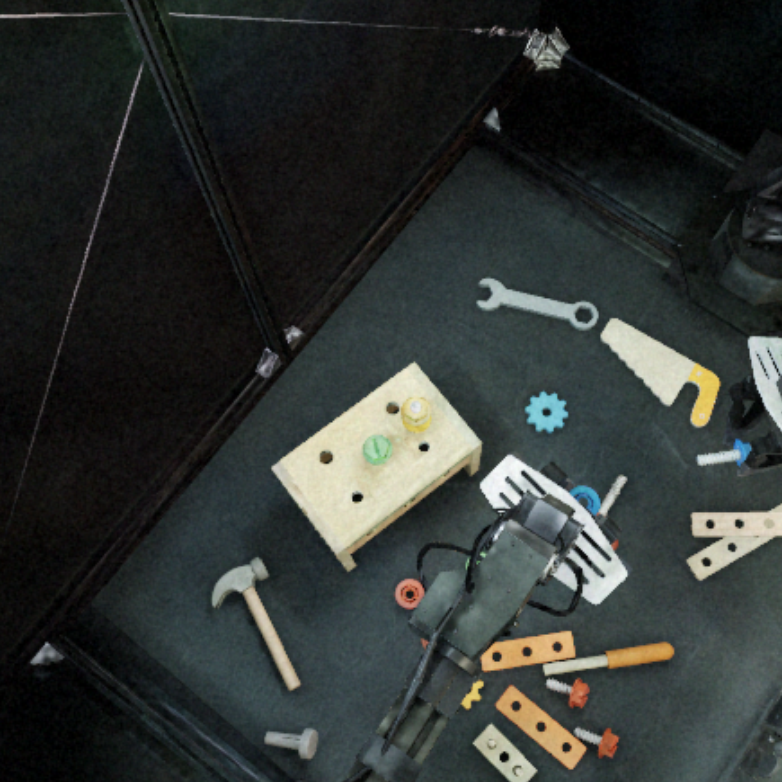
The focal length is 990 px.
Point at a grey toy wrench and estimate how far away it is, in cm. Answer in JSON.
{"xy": [550, 310], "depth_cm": 131.5}
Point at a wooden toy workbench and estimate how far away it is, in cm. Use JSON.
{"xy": [344, 531], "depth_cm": 109.5}
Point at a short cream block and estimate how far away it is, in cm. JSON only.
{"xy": [515, 755], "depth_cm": 111.3}
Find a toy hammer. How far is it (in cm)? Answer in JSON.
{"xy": [229, 583], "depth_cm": 117.7}
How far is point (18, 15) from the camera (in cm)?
60.1
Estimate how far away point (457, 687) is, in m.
0.73
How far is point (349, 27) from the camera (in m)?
0.97
